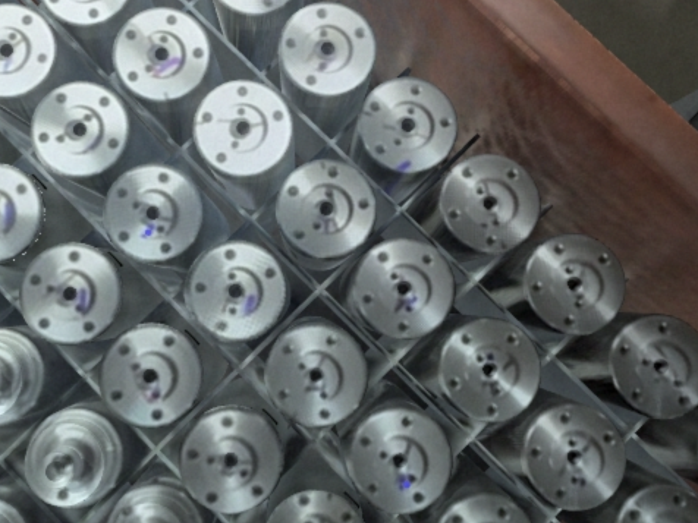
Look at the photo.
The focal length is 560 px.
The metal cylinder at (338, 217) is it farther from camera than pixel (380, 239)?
No.
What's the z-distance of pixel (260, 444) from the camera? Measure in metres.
0.205
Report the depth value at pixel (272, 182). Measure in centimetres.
23.4
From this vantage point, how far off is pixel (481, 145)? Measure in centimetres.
25.8
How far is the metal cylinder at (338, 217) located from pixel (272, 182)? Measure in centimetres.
3.9
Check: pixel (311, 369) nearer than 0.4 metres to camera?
Yes.
